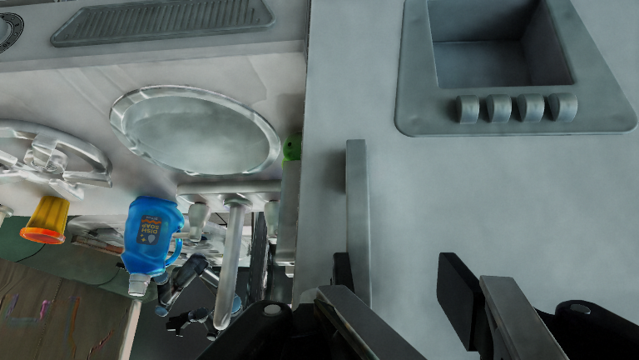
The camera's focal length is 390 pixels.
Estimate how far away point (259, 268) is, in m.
2.033
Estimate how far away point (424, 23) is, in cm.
26.9
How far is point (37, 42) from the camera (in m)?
0.331
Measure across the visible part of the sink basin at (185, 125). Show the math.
True size ≈ 16.2 cm
Edges: (109, 113), (279, 150)
Size in the image = √((279 - 109)² + (150 - 113)²) = 174 px
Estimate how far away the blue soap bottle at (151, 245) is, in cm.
51.0
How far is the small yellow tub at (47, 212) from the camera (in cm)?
55.1
